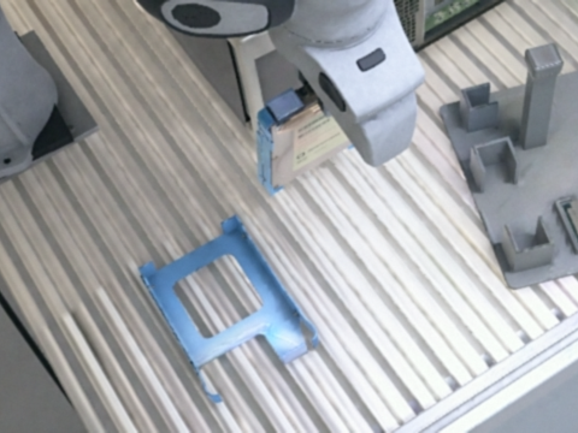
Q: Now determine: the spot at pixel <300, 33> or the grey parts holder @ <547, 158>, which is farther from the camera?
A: The grey parts holder @ <547, 158>.
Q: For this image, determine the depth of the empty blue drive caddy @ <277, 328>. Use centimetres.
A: Approx. 101.6 cm.
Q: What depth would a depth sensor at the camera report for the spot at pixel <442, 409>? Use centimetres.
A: Approx. 96.1 cm.
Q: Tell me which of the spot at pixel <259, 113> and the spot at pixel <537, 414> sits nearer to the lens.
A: The spot at pixel <259, 113>.
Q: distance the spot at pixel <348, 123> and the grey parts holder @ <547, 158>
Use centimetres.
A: Approx. 32.6 cm.
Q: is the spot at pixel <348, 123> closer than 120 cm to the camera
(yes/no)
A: Yes.
